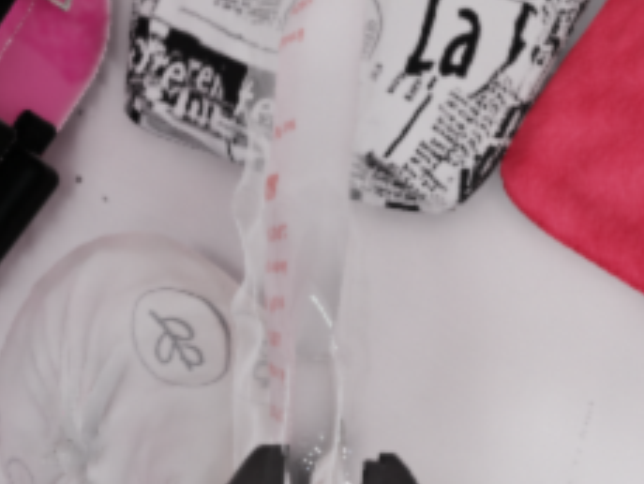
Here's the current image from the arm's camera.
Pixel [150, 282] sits 36 centimetres from the camera.
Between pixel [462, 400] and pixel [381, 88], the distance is 14 centimetres.
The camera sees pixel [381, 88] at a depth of 43 centimetres.
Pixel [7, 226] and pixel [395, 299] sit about 18 centimetres from each other.
